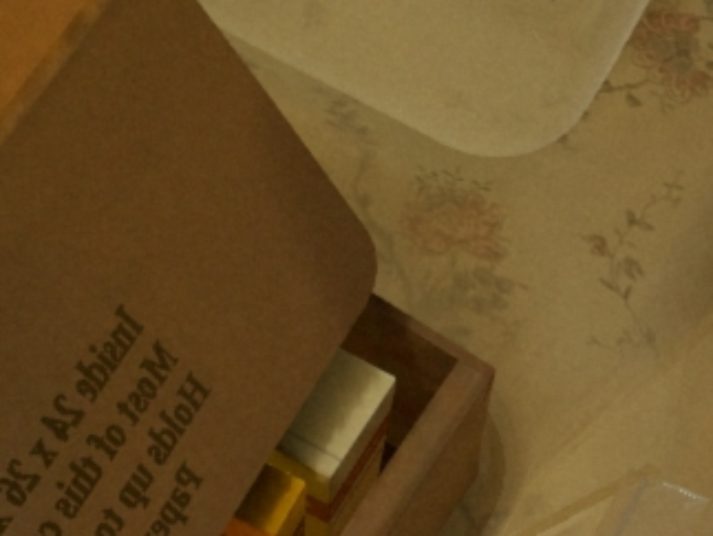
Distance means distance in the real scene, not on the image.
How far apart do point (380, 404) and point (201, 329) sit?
6.0 centimetres

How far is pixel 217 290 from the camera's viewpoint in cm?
23.8

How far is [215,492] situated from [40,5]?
99 millimetres

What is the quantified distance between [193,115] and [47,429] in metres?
0.07

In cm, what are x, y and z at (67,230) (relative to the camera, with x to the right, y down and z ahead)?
(-5.1, -0.6, 21.8)

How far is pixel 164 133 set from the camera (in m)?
0.23

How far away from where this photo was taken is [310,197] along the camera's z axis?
25.1 centimetres

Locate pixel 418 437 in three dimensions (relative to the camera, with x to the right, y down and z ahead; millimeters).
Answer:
(15, 40, 274)

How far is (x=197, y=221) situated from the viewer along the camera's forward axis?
0.23 meters

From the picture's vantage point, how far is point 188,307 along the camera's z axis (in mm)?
234

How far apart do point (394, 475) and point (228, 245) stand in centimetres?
7.0

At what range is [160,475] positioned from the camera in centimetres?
23.2

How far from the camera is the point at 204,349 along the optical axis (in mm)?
237

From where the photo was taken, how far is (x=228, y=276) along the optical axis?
0.24m

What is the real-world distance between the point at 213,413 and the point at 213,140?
2.14 inches

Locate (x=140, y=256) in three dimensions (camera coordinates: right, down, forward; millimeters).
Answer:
(-40, -2, 227)

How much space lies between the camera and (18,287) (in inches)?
8.36
